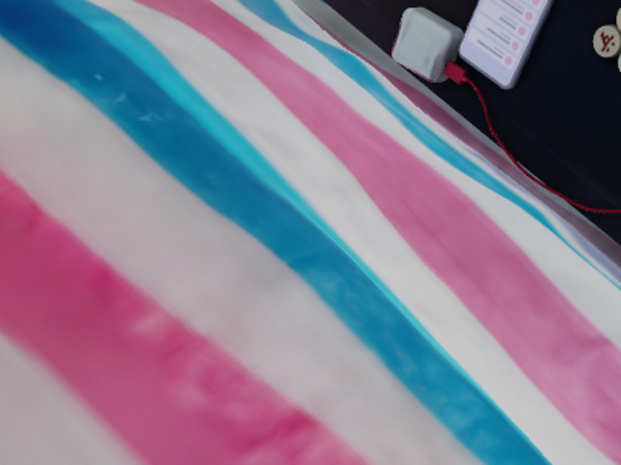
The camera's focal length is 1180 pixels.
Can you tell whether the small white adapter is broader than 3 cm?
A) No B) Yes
B) Yes
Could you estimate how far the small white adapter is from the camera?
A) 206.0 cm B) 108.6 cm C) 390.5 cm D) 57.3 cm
B) 108.6 cm
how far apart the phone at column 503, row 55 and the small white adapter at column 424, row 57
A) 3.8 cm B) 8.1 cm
B) 8.1 cm
